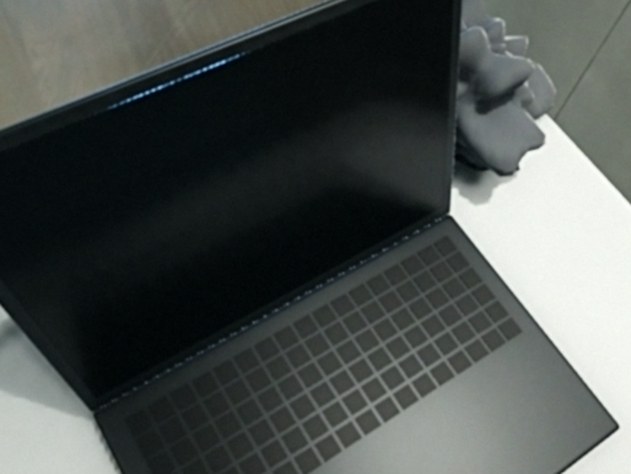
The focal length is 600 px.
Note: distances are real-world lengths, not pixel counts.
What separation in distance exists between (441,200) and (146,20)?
1421 mm

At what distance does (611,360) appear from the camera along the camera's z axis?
0.523 metres

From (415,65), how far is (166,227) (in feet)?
0.688

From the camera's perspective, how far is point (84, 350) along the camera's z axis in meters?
0.421

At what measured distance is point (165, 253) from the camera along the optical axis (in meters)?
0.411

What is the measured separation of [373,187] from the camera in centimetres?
48.6

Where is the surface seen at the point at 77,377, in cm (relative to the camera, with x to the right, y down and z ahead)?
(-17.1, 10.3, 43.2)

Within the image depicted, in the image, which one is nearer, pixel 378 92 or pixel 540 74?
pixel 378 92

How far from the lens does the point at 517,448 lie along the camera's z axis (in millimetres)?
463

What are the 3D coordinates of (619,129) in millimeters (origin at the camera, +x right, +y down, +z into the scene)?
(527, -183, 1026)

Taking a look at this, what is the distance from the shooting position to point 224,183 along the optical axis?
0.404 meters

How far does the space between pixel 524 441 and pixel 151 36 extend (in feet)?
5.055

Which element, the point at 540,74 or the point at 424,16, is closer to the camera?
the point at 424,16

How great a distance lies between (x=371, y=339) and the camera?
1.639 feet

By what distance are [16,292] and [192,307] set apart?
12.4cm

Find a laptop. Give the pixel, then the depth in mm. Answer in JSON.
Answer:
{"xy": [383, 450], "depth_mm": 457}

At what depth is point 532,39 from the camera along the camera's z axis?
1.180 m
